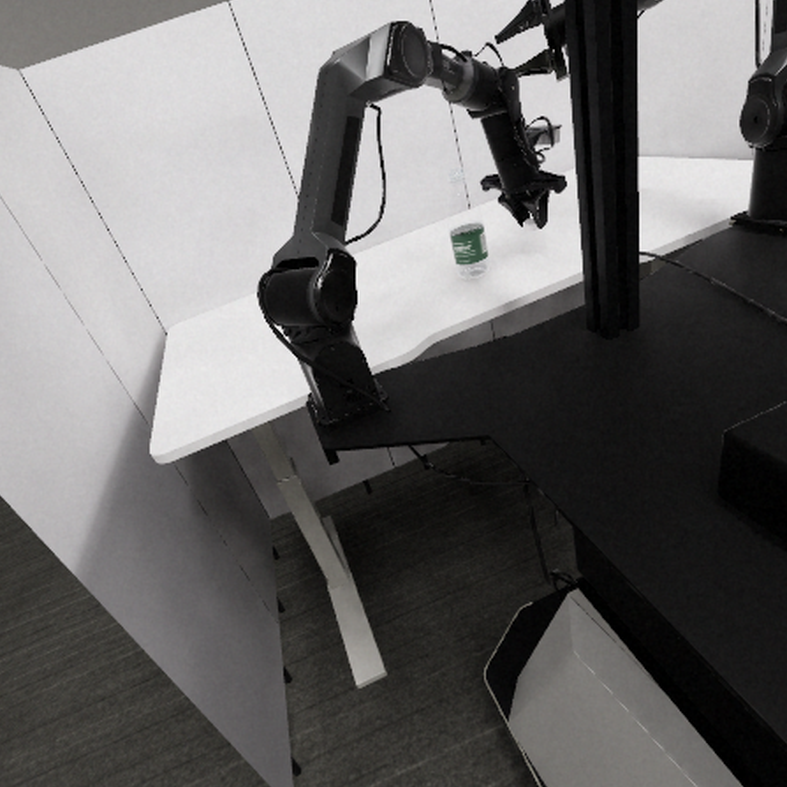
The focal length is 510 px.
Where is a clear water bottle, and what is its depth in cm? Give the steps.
Position in the image: (460, 228)
Edge pixels: (455, 167), (474, 277)
Size in pixels = √((474 − 455)² + (277 − 167)²) = 112 px
Physical size ≈ 17.9 cm
Distance = focal length × physical size ÷ size in pixels = 510 × 17.9 ÷ 112 = 81.5 cm
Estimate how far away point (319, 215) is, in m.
0.52
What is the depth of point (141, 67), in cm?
99.5
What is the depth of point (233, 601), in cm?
100.2
